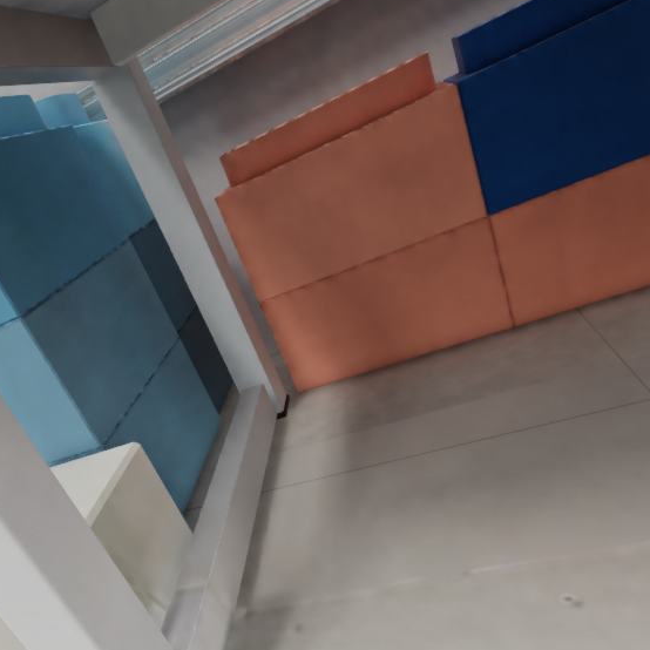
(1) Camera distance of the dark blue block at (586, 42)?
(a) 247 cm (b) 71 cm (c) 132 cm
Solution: (b) 71 cm
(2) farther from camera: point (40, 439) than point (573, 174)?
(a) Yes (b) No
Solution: (b) No
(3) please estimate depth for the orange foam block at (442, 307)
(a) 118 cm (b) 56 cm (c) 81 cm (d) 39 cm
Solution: (c) 81 cm
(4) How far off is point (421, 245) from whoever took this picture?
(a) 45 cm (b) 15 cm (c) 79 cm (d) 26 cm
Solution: (c) 79 cm
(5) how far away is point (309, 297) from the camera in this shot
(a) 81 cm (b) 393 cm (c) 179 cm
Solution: (a) 81 cm
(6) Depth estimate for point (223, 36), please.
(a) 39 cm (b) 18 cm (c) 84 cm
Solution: (c) 84 cm
